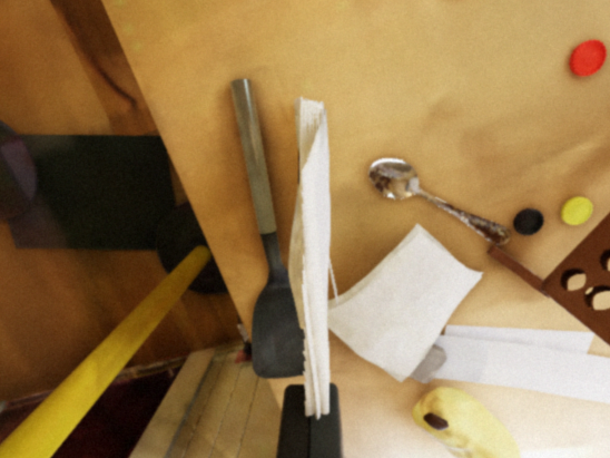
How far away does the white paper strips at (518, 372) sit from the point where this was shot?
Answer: 447 mm.
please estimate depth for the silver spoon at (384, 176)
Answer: 375 mm.
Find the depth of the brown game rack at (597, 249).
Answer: 322 mm.
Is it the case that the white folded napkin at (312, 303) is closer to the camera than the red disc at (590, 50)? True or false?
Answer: True.
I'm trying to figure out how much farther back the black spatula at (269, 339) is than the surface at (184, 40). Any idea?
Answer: 66 mm.
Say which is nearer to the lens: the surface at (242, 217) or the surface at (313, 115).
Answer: The surface at (313, 115).
